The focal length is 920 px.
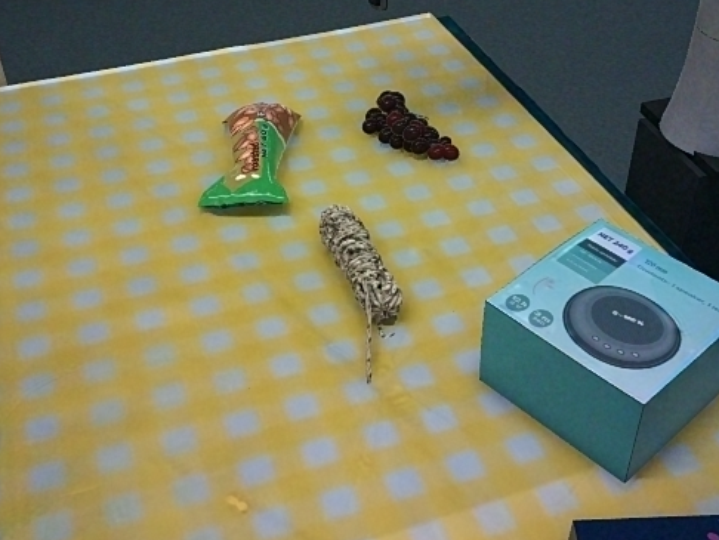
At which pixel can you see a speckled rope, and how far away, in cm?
[346, 249], 92.7 cm

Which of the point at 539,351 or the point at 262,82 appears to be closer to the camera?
the point at 539,351

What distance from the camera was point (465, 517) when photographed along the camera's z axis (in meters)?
0.727

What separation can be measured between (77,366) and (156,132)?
1.363ft

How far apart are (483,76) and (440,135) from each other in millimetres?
169

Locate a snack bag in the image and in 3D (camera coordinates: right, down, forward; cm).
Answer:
[255, 166], at (-12.0, -11.9, 105.3)

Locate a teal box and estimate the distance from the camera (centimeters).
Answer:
(645,367), 71.4 centimeters

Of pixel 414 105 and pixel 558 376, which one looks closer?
pixel 558 376

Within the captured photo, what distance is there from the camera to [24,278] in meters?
0.964

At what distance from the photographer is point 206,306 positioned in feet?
3.032

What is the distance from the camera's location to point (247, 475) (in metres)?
0.764

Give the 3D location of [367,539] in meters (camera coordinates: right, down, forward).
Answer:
(0.006, 0.208, 0.714)

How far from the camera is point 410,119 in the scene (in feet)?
3.692

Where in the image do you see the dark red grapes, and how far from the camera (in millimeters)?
(407, 132), 1101 millimeters

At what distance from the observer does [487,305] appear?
0.778m

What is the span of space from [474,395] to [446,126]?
1.513 feet

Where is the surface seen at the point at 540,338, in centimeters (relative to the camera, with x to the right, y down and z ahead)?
(14.6, 5.5, 74.2)

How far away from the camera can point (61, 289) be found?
0.951m

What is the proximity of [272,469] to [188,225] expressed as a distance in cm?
35.9

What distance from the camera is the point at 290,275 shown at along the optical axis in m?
0.958

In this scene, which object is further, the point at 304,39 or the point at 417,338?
the point at 304,39
